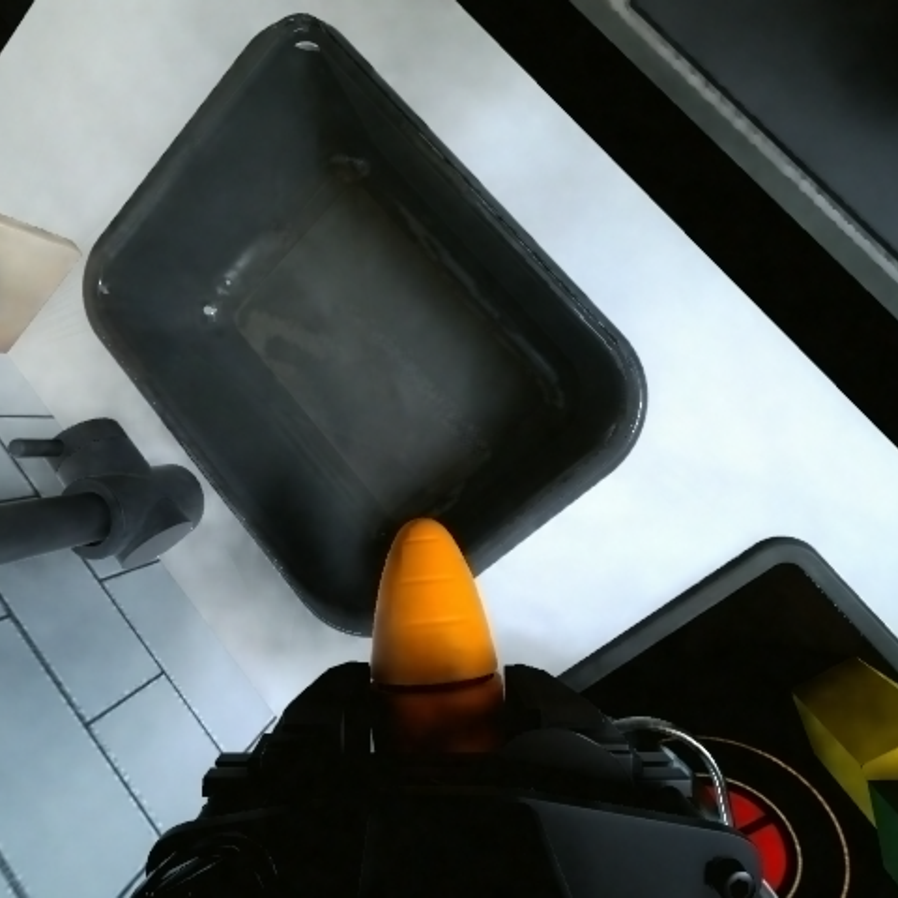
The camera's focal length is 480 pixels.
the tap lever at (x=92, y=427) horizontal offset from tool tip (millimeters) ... 148 left
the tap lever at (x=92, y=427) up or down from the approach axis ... up
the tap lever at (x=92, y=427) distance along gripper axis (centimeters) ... 6.1
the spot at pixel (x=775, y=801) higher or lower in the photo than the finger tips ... lower
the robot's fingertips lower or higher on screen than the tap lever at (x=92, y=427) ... lower
